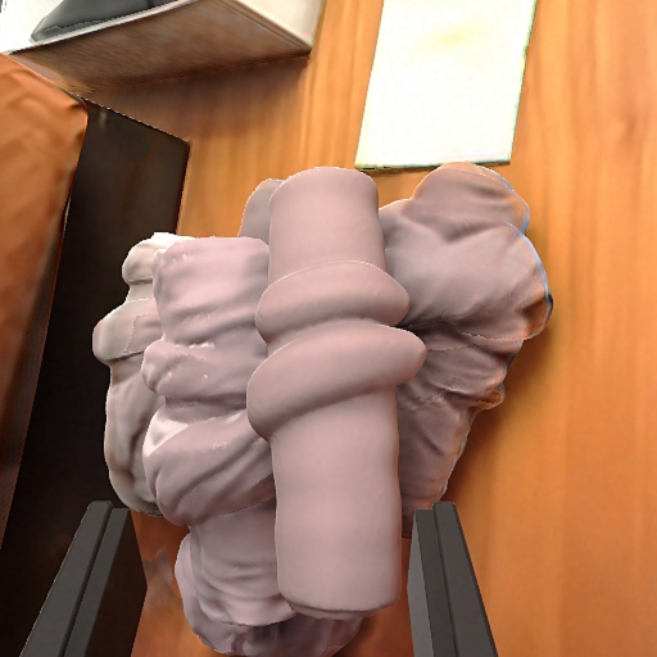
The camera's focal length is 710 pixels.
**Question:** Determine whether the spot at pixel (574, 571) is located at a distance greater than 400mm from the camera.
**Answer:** No

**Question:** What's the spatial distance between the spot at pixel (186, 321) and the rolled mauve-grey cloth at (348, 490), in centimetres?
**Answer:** Approximately 7.2cm

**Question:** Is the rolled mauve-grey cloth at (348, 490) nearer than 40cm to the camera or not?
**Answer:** Yes

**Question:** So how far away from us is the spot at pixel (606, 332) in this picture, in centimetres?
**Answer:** Approximately 20.0cm

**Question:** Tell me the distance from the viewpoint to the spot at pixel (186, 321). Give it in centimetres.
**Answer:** Approximately 20.5cm

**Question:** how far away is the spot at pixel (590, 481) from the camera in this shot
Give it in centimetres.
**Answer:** Approximately 19.6cm

